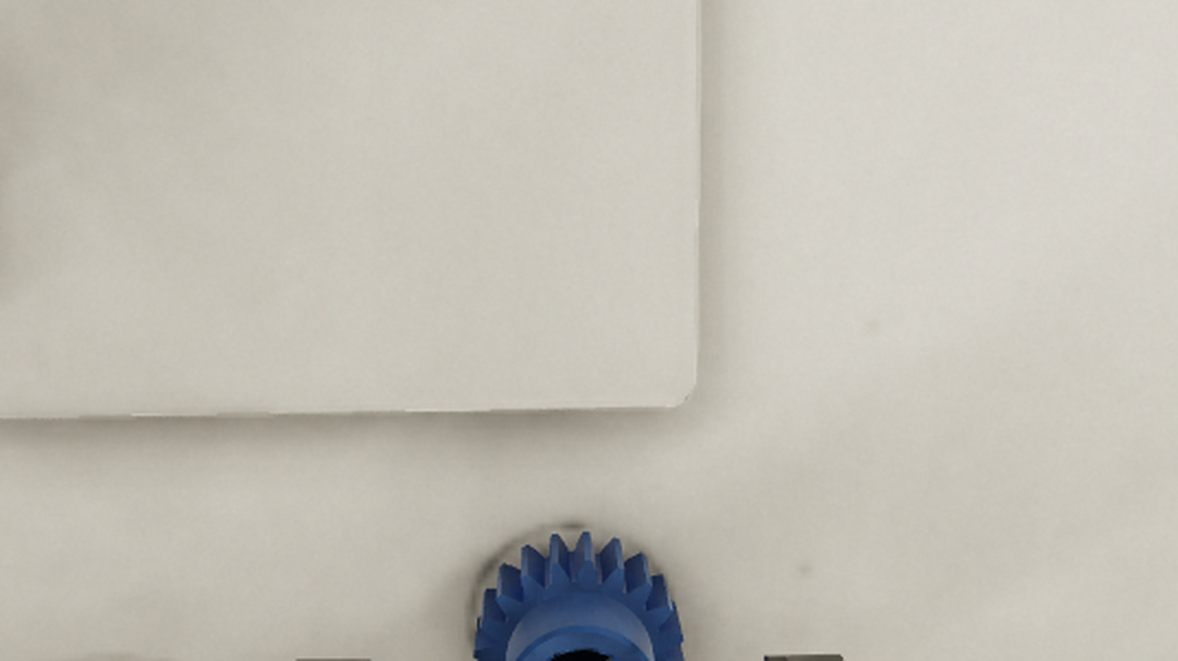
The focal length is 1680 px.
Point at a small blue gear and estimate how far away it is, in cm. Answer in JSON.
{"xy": [636, 616], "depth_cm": 17.5}
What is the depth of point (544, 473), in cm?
18.1
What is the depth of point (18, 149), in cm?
15.8
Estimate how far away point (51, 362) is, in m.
0.164
